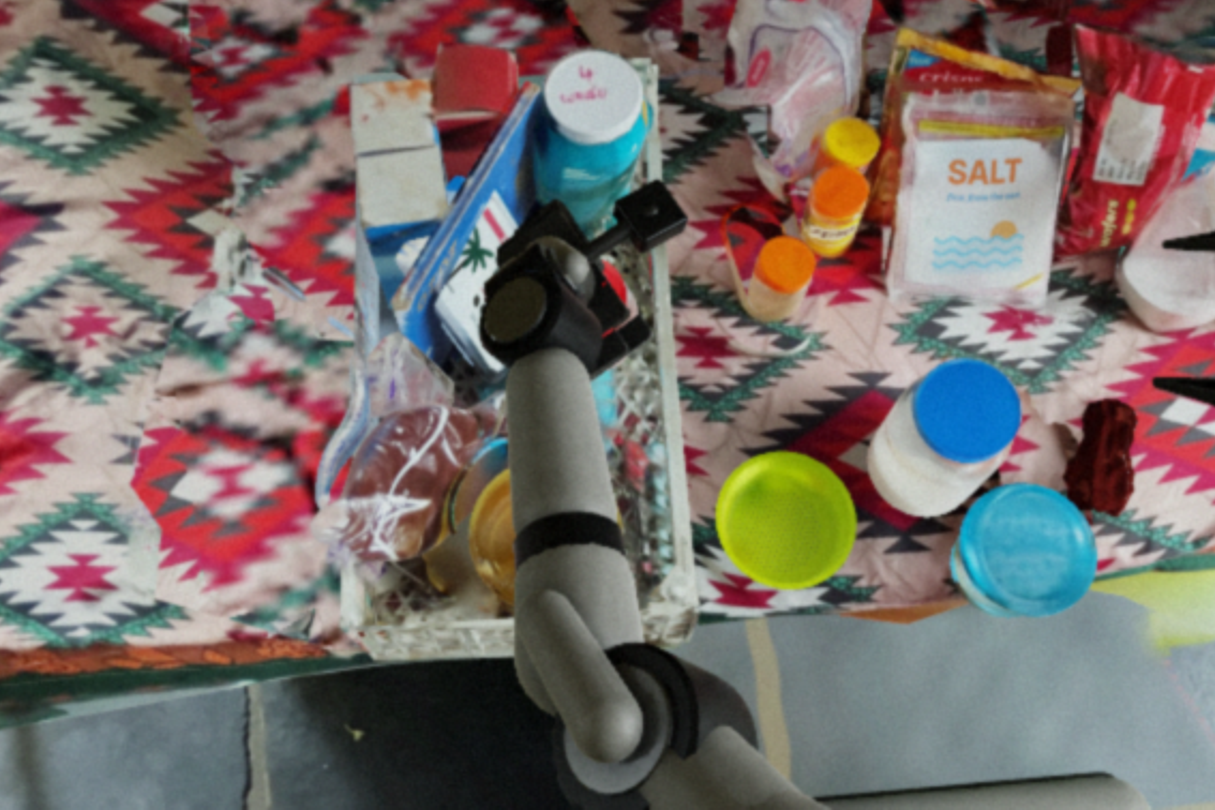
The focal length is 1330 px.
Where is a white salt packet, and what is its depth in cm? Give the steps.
Pixel: (988, 234)
Edge pixels: (969, 301), (989, 88)
Apparent size = √((989 − 969)² + (301 − 88)²) = 214 px
Physical size ≈ 19.3 cm
Distance from the camera = focal length × physical size ÷ apparent size = 1330 × 19.3 ÷ 214 = 119.9 cm
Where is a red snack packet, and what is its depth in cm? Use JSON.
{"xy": [1119, 76], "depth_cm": 112.3}
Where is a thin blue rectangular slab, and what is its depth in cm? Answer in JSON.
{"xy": [511, 140], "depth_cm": 110.3}
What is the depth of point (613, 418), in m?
1.183
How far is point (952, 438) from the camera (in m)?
0.995
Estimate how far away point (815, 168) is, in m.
1.250
